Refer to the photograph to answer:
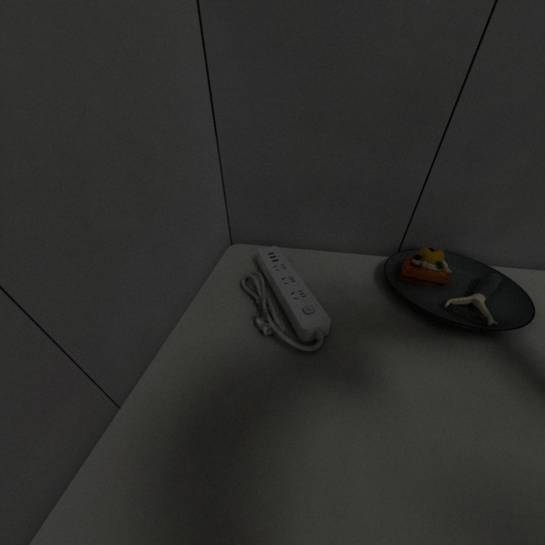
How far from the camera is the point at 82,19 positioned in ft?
0.608

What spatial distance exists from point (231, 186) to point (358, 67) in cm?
29.6

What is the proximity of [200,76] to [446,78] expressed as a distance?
37.9 centimetres

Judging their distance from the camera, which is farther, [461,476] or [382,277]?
[382,277]

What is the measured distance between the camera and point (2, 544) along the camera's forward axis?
0.554ft

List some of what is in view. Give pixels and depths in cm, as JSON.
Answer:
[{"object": "white power strip", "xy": [295, 295], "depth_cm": 37.2}, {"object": "white electrical accessory", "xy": [269, 314], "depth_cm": 35.6}]

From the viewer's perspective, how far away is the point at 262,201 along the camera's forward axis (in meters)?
0.502

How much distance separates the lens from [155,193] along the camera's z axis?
290mm

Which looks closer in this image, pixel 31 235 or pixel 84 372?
pixel 31 235

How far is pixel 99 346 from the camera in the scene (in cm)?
23.3

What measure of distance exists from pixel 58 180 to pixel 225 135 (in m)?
0.329

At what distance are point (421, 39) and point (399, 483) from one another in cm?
54.5

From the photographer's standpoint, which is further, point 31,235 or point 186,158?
point 186,158

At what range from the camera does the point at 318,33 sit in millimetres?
331

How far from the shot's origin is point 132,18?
231 mm

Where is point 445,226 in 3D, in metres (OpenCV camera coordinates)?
(0.357, -0.094, 0.462)

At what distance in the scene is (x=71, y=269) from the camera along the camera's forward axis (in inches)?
7.75

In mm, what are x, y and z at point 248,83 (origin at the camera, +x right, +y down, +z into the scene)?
(-40, -320, 381)
